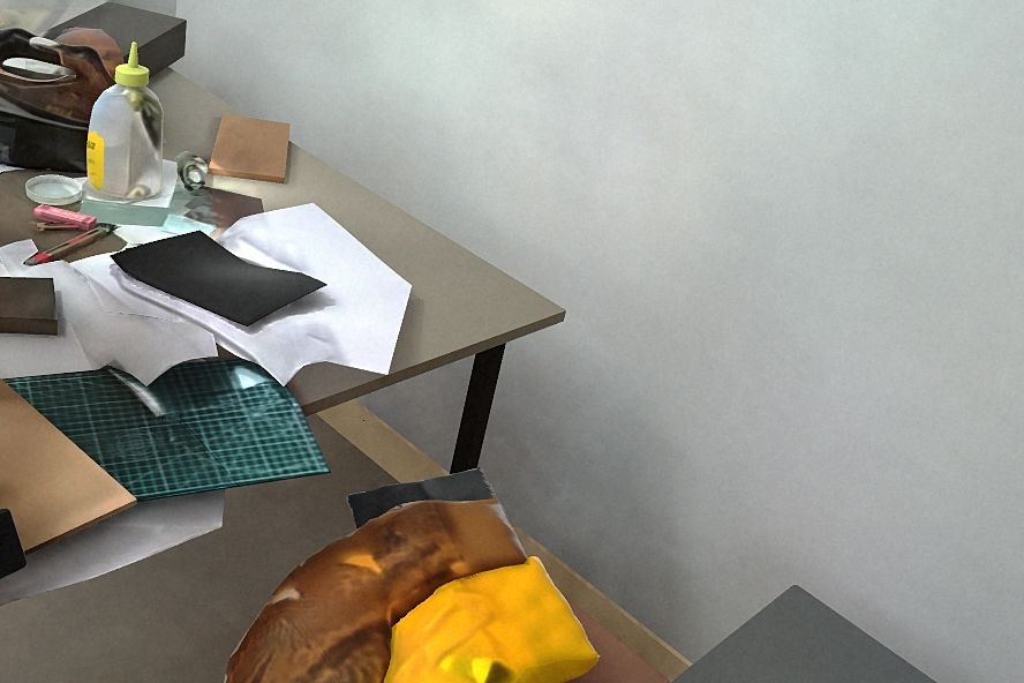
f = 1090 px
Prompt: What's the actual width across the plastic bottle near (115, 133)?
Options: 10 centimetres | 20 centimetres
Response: 10 centimetres

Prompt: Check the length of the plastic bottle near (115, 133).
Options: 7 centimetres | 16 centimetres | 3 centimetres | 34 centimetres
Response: 16 centimetres

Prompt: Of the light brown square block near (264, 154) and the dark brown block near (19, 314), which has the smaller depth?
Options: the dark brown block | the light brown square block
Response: the dark brown block

